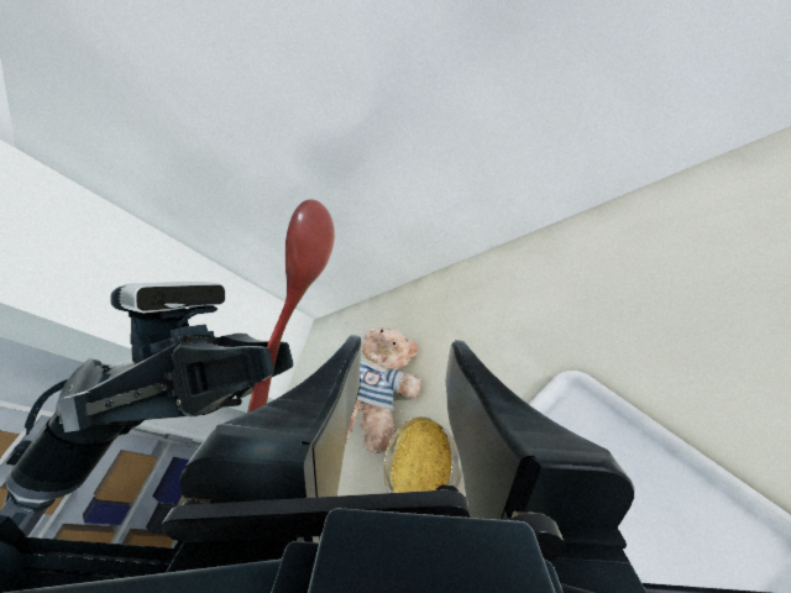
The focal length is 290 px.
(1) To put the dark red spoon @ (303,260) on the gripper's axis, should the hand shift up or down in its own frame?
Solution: Up
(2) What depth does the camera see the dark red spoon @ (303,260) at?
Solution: 182 millimetres
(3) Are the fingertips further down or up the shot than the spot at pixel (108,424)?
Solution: Up
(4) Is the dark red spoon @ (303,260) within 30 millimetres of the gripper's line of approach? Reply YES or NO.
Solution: NO
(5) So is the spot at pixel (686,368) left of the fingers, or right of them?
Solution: Right
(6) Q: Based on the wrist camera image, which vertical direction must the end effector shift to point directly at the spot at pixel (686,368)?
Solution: Down
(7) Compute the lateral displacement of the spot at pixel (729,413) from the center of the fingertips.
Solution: Right 357 millimetres
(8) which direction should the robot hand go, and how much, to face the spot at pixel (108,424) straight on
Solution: Left 296 millimetres, then down 160 millimetres
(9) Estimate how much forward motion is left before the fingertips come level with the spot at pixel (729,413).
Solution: 148 millimetres
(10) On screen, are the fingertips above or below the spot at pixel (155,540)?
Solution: Above
